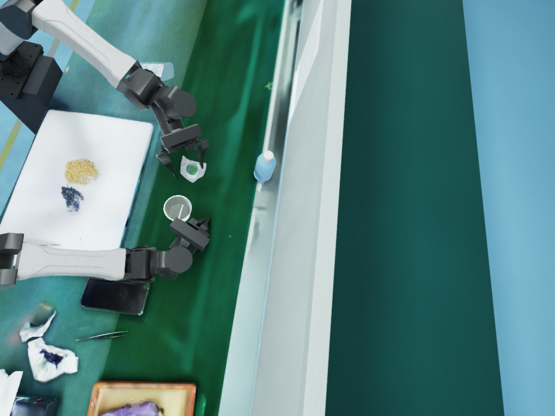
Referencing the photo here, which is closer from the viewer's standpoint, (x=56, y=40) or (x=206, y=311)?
(x=206, y=311)

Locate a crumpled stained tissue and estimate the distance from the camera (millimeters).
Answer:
[43,356], 719 millimeters

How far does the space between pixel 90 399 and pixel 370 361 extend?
27.58 inches

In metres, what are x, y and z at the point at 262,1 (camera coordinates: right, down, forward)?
(-0.059, -0.786, 1.193)

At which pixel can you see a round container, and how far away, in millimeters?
(179, 209), 886 millimeters

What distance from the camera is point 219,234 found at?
2.914 ft

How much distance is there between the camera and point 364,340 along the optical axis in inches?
34.39

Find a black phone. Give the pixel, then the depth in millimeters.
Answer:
[100, 299], 770 millimeters

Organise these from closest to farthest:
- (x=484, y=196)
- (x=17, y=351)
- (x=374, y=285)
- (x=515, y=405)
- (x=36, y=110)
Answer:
(x=17, y=351), (x=374, y=285), (x=36, y=110), (x=515, y=405), (x=484, y=196)

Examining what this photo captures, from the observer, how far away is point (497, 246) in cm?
194.9

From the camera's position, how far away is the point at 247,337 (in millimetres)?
812

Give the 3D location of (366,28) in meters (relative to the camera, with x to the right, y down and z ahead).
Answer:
(0.355, -0.721, 1.255)

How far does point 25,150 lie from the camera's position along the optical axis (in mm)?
1587

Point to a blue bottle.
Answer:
(262,164)

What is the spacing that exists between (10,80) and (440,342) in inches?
57.49

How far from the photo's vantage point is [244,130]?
3.301ft

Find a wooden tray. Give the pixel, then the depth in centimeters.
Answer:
[179,398], 73.7 centimeters

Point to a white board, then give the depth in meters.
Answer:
(41,168), 0.832 meters

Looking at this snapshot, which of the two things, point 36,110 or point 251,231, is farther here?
point 36,110

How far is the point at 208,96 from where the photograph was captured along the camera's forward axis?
1021 mm

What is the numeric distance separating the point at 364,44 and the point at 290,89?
403mm

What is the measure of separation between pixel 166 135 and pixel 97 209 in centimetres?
30.7

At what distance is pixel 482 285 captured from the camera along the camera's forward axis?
99.7 cm
